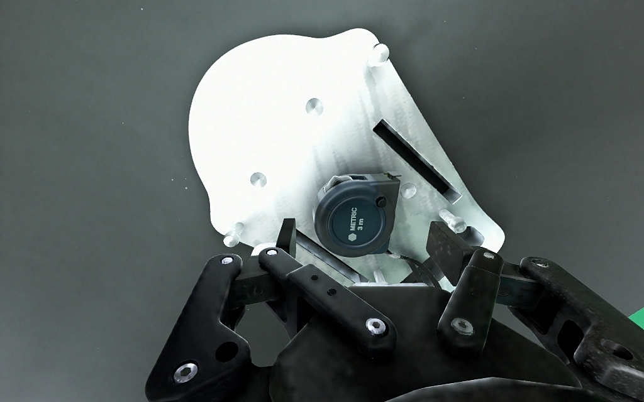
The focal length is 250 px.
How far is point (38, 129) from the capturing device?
0.643 ft

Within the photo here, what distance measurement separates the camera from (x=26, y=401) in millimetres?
312

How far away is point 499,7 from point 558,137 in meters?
0.12

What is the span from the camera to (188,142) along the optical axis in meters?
0.20

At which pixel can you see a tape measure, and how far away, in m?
(370, 213), 0.174 m

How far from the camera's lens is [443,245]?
5.50 inches

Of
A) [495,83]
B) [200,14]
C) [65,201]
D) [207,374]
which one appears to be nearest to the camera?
[207,374]

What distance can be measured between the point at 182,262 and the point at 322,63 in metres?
0.22

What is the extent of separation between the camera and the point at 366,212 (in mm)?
173

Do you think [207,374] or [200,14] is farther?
[200,14]

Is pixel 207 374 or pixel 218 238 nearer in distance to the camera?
pixel 207 374

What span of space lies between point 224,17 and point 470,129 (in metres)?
0.21

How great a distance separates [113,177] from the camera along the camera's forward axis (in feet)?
0.69

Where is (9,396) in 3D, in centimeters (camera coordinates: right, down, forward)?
(-38.9, 24.3, 30.8)

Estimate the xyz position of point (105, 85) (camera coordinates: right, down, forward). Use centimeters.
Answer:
(-16.3, -8.7, 18.6)

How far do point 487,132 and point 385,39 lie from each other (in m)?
0.11

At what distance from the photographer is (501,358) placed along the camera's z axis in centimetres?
6.8

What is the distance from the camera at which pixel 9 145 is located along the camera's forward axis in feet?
0.65
